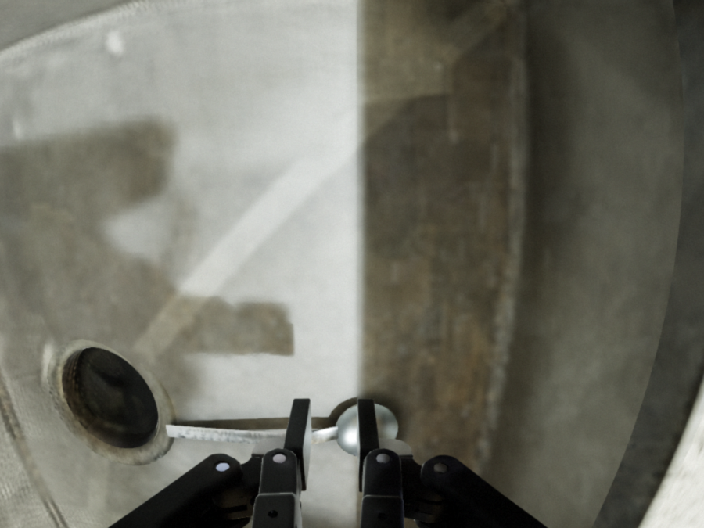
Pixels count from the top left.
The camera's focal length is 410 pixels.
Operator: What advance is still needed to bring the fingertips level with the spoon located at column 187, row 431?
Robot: Approximately 6.5 centimetres.
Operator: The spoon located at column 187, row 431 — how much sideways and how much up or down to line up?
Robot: Needs 10.2 centimetres to the left and 6.0 centimetres down to point at the spoon located at column 187, row 431.
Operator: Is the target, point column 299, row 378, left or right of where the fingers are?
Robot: Left, that's it.
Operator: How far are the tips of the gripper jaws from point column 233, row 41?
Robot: Roughly 20.0 centimetres.
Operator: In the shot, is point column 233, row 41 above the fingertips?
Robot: Yes.
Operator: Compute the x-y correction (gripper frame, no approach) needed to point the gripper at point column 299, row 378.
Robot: To line the gripper up with point column 299, row 378 in its own frame, it should move 2.2 centimetres to the left and 1.9 centimetres down.
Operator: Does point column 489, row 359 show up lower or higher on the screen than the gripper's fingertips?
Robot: In the 2D image, point column 489, row 359 appears higher than the gripper's fingertips.
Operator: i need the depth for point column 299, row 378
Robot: Around 24.9 centimetres.
